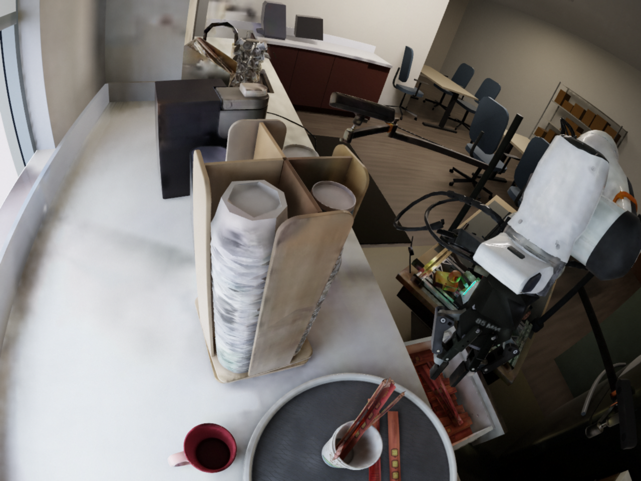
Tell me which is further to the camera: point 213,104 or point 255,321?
point 213,104

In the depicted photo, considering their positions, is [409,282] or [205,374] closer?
[205,374]

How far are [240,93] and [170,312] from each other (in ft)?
2.102

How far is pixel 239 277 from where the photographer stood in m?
0.370

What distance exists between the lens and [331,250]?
1.268 feet

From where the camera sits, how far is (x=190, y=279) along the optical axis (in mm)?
762

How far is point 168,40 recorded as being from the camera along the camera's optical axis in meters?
1.217

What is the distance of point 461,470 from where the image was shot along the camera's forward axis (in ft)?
4.221

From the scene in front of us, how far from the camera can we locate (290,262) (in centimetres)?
36.6

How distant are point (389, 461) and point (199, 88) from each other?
42.11 inches

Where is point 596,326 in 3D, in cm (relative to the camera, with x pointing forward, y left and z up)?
(78.2, -94.3, -29.4)

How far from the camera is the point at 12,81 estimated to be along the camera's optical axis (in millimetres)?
572

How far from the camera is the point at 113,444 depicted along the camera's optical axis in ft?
1.437

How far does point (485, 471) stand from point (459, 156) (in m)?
1.655

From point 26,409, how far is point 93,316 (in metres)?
0.284

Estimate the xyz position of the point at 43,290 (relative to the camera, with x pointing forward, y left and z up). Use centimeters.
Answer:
(59.5, 70.4, -12.8)

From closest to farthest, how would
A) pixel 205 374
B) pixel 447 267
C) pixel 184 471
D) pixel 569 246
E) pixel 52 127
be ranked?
pixel 569 246 < pixel 184 471 < pixel 205 374 < pixel 52 127 < pixel 447 267
